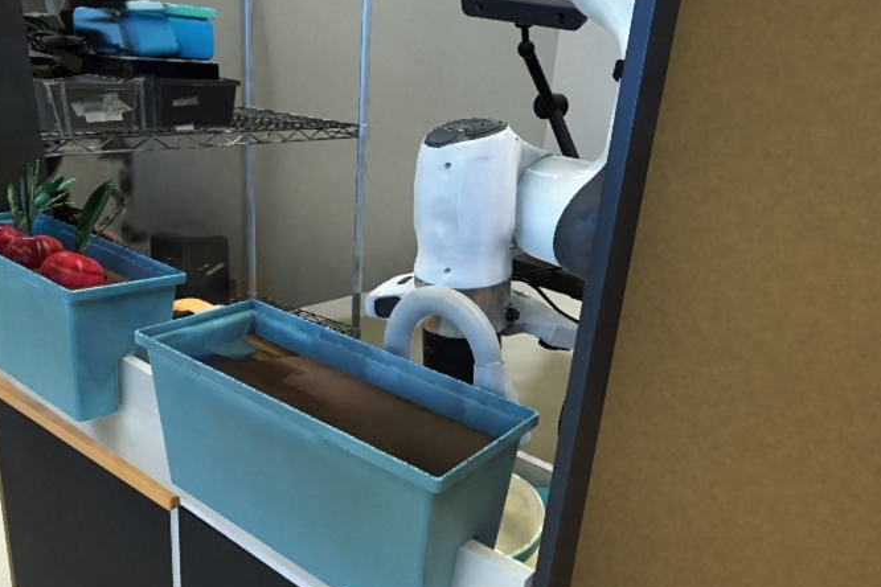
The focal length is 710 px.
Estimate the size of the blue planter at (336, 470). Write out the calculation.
Physical size ~ 24.9 cm
Edges: (156, 399), (497, 534)
Apparent size = sqrt((497 - 156)**2 + (534 - 399)**2) = 367 px
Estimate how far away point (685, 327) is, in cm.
33.7
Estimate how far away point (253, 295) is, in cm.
233.3
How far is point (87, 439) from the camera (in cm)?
64.4
